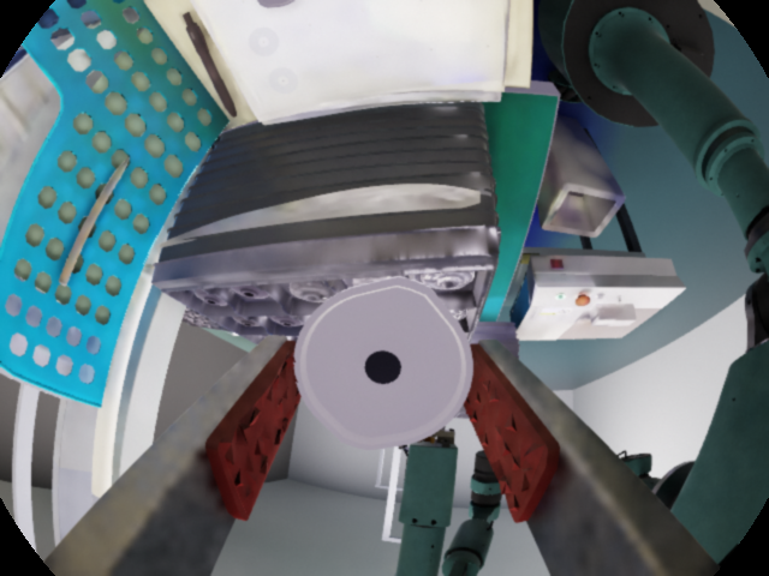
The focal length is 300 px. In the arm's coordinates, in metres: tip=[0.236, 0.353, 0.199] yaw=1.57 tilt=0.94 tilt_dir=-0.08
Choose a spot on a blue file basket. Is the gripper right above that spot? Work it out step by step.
Blue file basket: pixel (100, 353)
Spot straight below the gripper: (420, 42)
Gap right in the image ≈ -0.203 m
Gap up in the image ≈ -0.084 m
Image right, in the arm's axes = (cos(yaw), sin(yaw)) = (cos(1.57), sin(1.57)) = (0.001, 1.000)
Image up, in the arm's axes = (-sin(yaw), cos(yaw)) = (-1.000, 0.001)
Move = gap right × image right + gap up × image up = -0.203 × (0.001, 1.000) + (-0.084) × (-1.000, 0.001) = (0.084, -0.203) m
Target = tip + move = (0.236, 0.353) + (0.084, -0.203) = (0.320, 0.150) m
Distance to move = √(0.084² + (-0.203)²) = 0.220 m
Lined up (within 0.02 m)? 0.220 ≥ 0.02, so no
